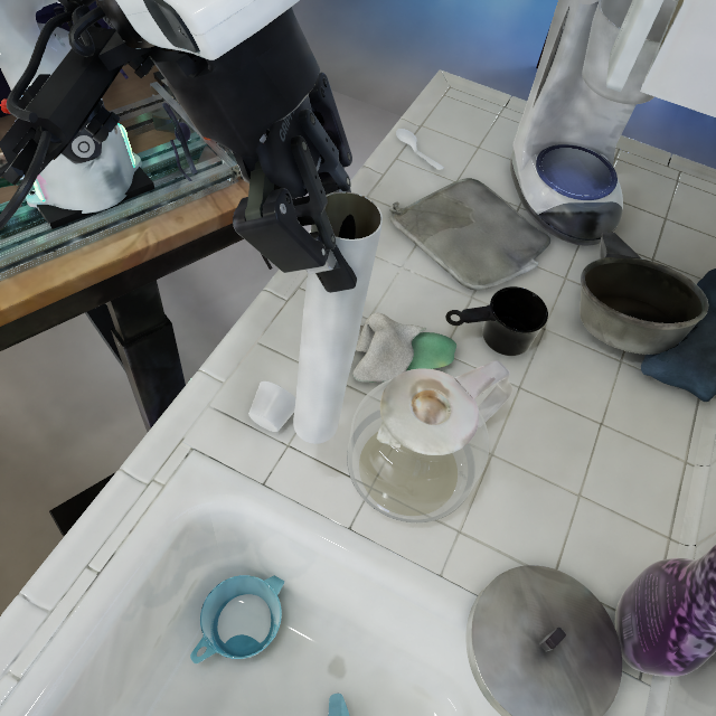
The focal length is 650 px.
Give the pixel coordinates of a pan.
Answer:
[657,295]

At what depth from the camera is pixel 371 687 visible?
0.808 meters

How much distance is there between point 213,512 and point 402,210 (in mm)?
543

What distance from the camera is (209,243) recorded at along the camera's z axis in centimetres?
111.8

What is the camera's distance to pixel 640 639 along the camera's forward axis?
62.6cm

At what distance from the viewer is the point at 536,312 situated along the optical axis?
88.1 centimetres

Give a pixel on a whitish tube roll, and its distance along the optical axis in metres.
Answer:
(331, 359), 0.504 metres

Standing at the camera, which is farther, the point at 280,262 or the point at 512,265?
the point at 512,265

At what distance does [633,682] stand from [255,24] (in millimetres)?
695

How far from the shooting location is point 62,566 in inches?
26.50

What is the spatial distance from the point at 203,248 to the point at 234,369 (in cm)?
36.7

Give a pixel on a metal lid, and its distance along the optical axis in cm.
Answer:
[519, 658], 64.2 cm

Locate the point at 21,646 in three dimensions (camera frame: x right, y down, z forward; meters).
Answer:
(-0.326, 0.279, 0.629)

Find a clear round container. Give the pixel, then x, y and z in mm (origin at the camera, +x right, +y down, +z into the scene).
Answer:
(443,451), at (83, 91, 630)

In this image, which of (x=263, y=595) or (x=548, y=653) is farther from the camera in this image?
(x=263, y=595)

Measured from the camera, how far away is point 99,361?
1885mm

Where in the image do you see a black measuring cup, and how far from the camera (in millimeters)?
(501, 332), 848 millimeters

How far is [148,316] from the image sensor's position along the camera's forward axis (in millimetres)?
1170

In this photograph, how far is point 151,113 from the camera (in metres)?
1.152

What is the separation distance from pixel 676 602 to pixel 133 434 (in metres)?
1.486

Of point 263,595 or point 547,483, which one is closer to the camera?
point 547,483

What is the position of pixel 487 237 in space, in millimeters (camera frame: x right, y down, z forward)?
(198, -184, 993)
